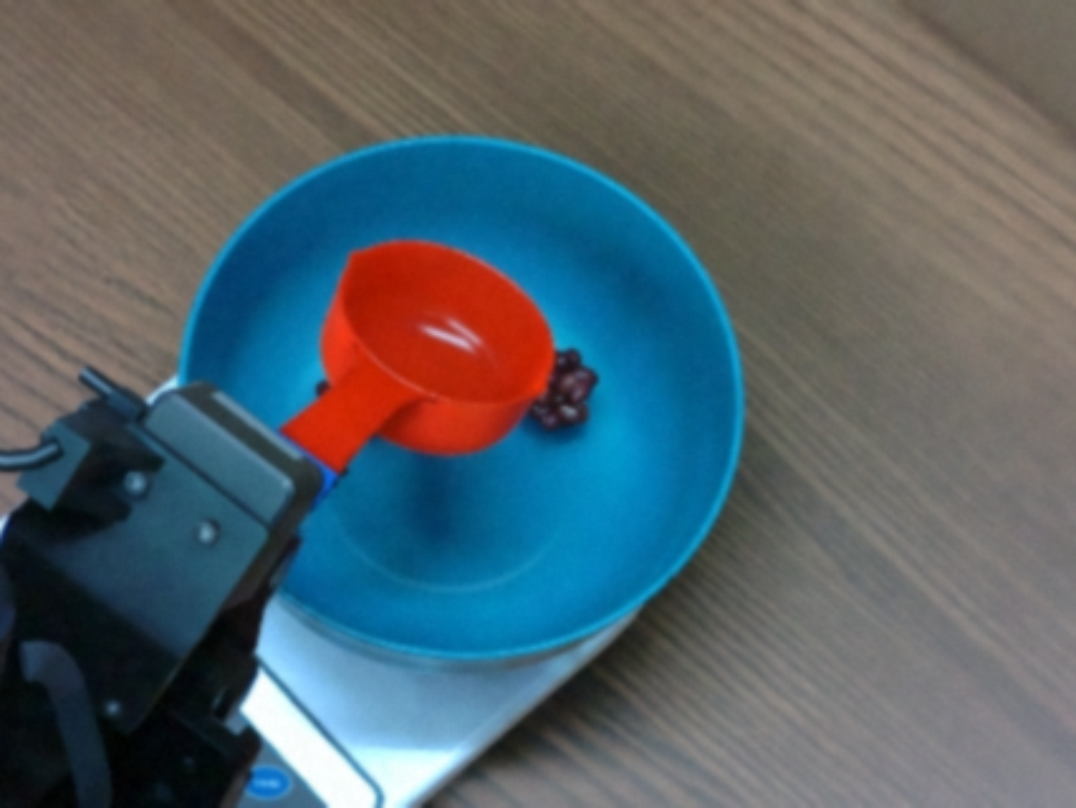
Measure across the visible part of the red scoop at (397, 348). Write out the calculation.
Physical size ~ 6.4 cm
Edge pixels: (359, 250), (438, 454)
Size in the image = sqrt((438 - 359)**2 + (454 - 250)**2) = 219 px
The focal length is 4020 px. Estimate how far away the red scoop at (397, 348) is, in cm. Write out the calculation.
Distance from the camera = focal length * physical size / size in the image = 4020 * 6.4 / 219 = 117.5 cm
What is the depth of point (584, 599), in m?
1.228
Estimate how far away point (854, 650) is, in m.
1.279
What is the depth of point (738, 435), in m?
1.188
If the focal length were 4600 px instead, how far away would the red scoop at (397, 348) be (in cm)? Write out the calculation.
Distance from the camera = focal length * physical size / size in the image = 4600 * 6.4 / 219 = 134.4 cm
